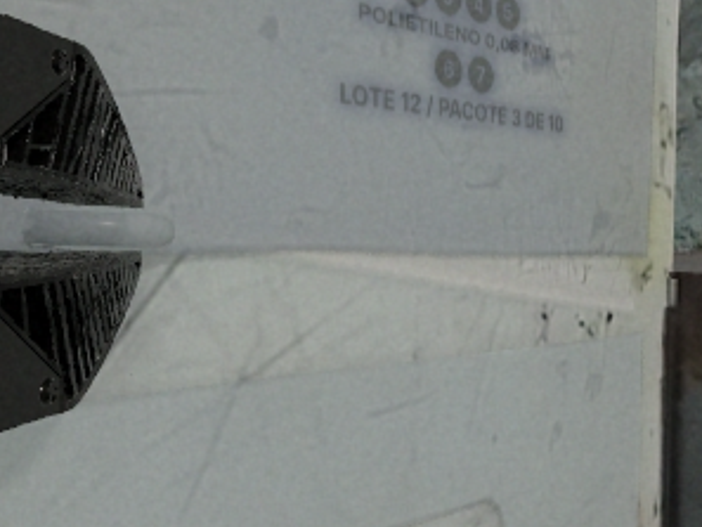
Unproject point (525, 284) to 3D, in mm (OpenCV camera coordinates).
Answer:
(66, 8, 306)

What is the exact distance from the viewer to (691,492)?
36.2 centimetres

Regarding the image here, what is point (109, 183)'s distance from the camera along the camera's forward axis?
171 millimetres

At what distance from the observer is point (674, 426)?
0.367 meters

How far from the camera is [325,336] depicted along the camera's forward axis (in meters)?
0.250

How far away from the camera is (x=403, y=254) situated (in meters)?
0.267

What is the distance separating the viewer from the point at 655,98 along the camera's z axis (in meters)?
0.355

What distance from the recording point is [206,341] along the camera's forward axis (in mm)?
226

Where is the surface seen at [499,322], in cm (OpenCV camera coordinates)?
(5.5, 2.1, 29.8)

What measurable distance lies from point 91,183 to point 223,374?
0.083m

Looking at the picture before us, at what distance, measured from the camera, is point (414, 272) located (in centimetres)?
27.1

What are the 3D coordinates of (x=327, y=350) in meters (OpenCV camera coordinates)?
(-0.007, 0.026, 0.251)

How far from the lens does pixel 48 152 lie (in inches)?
5.78
